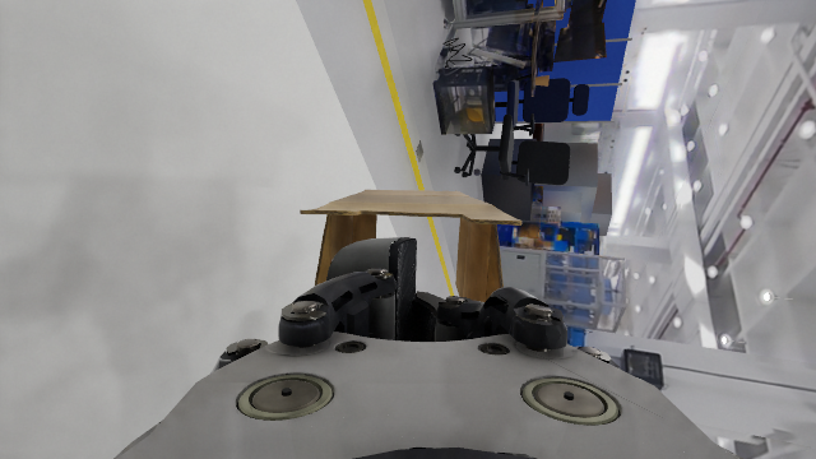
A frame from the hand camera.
**Question:** The gripper should point straight at the spot at <38, 241>. How far must it move in each in-plane direction? Reply in plain English.
**Answer:** Shift it 21.1 cm to the left and 1.7 cm up.

**Question:** Need the vertical delta between the gripper's pointing axis and the spot at <128, 198> in gripper coordinates. Reply in plain English.
**Answer:** Around 4.0 cm up, I think.

**Question:** State the distance between the gripper fingertips and the brown cardboard carton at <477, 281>. Reply in plain English.
**Answer:** roughly 8.1 cm

**Question:** Along the direction of approach, how far does the spot at <168, 300> lie ahead of the tips? Reply in plain English.
**Answer:** Still 14.9 cm.

**Question:** teleop check: sideways distance from claw to the spot at <128, 198>? Reply in plain English.
**Answer:** Roughly 19.3 cm to the left.

